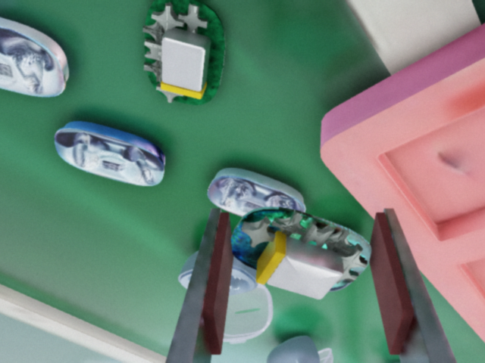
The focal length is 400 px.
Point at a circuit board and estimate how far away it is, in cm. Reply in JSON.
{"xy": [310, 268], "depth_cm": 13.9}
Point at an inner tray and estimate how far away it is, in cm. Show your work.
Pixel: (103, 156)
Edges: (54, 137), (164, 168)
Apparent size = sqrt((164 - 54)^2 + (168 - 137)^2) = 114 px
Actual size ≈ 6.0 cm
Depth = focal length * actual size / apparent size = 400 * 6.0 / 114 = 21.1 cm
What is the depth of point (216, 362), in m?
0.50
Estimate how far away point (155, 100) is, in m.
0.20
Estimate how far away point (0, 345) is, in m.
0.56
